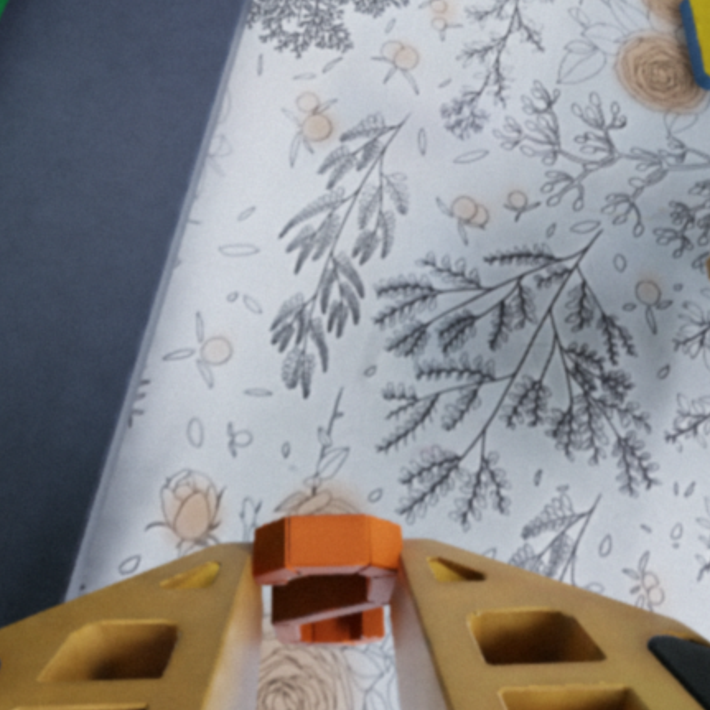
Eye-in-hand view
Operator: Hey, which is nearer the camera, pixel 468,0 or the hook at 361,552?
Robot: The hook at 361,552.
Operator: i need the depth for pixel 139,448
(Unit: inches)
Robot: Approximately 8in.
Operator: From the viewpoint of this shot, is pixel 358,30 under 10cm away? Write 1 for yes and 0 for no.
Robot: 0
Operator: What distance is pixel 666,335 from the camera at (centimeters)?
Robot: Approximately 23cm.
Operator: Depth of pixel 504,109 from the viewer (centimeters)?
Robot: Approximately 25cm.
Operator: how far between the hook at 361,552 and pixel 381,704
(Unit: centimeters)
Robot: Approximately 13cm.
